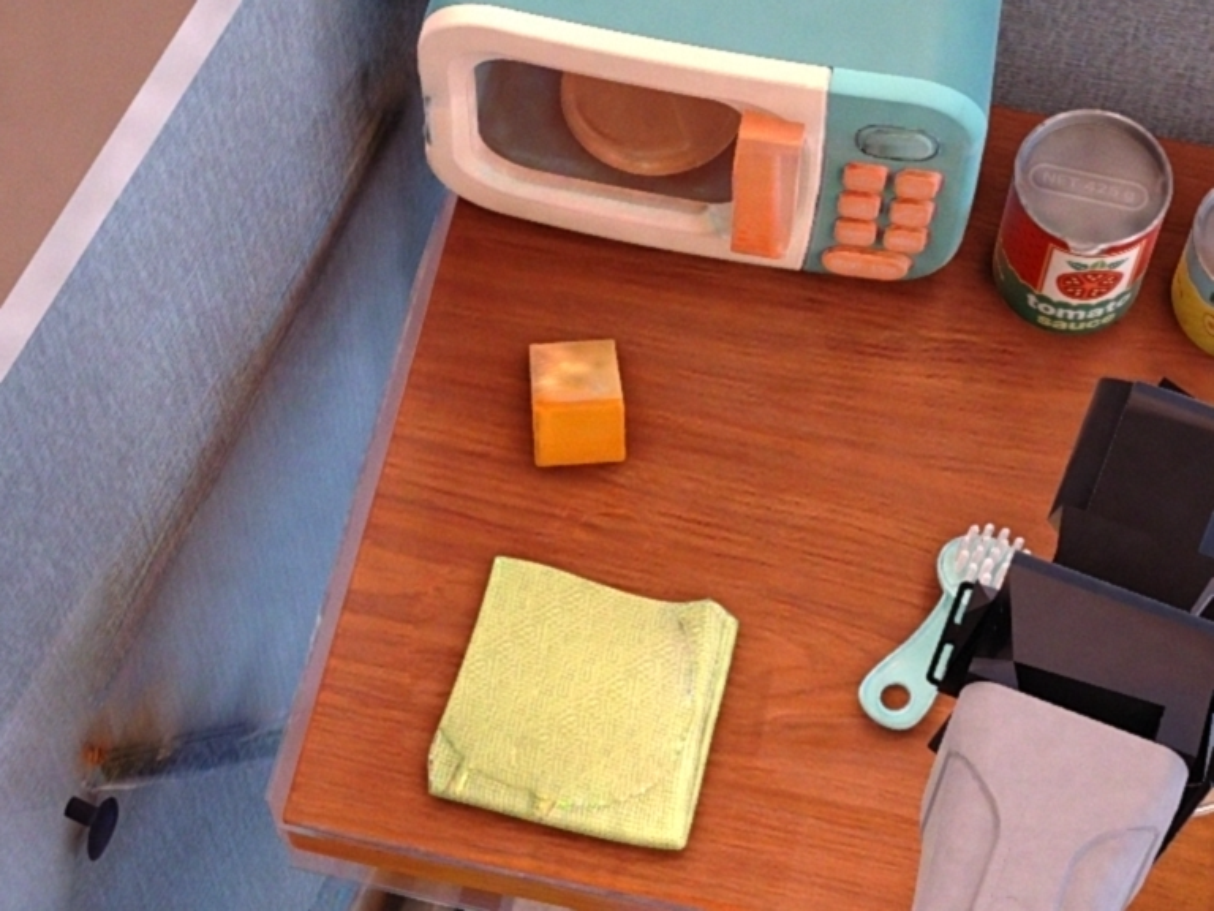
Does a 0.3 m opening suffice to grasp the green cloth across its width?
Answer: yes
